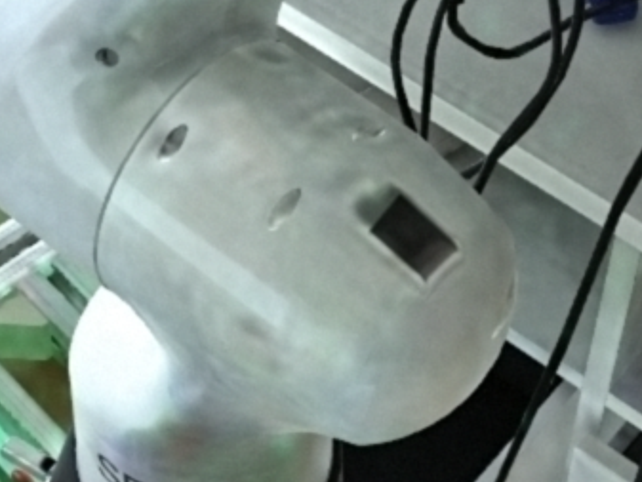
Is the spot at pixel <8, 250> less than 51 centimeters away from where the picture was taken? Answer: no
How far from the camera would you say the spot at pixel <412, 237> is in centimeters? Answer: 74.9 centimeters
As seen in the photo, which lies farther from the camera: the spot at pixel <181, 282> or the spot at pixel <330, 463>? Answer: the spot at pixel <330, 463>
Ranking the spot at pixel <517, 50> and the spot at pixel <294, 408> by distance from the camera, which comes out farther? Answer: the spot at pixel <517, 50>
